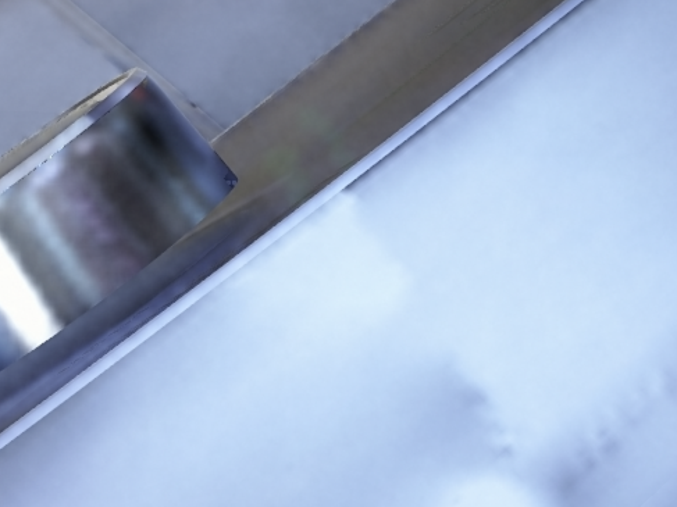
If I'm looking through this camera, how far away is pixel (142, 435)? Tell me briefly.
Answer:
I'd say 39.2 cm.
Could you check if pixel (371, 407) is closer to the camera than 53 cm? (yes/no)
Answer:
yes
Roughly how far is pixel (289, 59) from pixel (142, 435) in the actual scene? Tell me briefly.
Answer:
~24.9 cm
